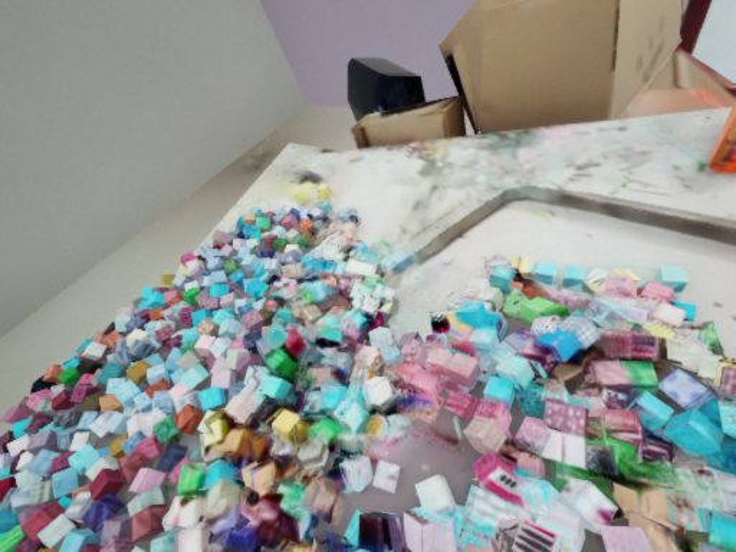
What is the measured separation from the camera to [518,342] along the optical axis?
280 millimetres

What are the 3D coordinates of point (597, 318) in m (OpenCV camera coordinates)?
(0.219, 0.040, 0.303)

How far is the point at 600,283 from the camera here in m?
0.344

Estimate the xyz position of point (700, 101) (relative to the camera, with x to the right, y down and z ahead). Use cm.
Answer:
(58.8, -30.9, 56.2)

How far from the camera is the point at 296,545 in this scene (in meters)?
0.254

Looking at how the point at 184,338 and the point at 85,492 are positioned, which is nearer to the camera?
the point at 85,492

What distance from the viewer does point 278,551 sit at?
266 mm

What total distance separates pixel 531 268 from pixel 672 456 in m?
0.217

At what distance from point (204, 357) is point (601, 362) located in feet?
1.460

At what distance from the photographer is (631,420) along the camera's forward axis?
23.2 centimetres

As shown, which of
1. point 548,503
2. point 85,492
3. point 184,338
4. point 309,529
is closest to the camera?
point 548,503

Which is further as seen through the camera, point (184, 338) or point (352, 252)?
point (352, 252)

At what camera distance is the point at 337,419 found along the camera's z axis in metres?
0.314

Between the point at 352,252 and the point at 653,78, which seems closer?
the point at 352,252

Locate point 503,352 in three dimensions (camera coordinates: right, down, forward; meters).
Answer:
(0.122, 0.069, 0.286)

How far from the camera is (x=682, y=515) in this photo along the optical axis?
19.2 centimetres

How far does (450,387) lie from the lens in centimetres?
29.0

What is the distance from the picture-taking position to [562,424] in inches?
9.03

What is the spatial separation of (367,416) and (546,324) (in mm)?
189

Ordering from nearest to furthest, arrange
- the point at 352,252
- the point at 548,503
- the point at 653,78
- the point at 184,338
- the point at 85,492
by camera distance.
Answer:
1. the point at 548,503
2. the point at 85,492
3. the point at 184,338
4. the point at 352,252
5. the point at 653,78

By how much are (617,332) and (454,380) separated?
142 millimetres

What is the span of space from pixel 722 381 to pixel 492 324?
154 mm

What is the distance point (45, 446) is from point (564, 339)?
0.590 meters
